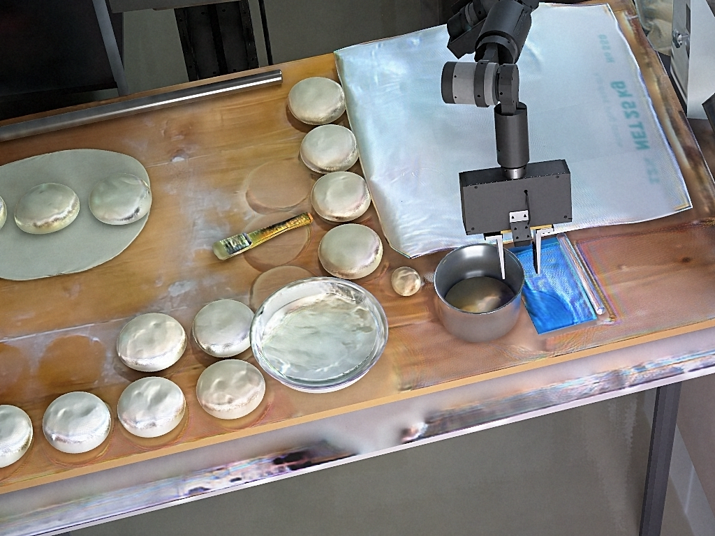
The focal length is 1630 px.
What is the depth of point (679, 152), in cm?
268.4
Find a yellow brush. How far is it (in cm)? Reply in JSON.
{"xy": [223, 246], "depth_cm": 261.3}
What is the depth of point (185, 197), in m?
2.701
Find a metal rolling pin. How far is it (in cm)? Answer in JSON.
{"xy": [204, 90], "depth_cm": 282.3}
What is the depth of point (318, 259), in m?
2.597
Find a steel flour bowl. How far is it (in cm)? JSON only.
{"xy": [342, 334], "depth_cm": 246.6}
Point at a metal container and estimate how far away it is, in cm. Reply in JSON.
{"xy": [489, 306], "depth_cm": 249.0}
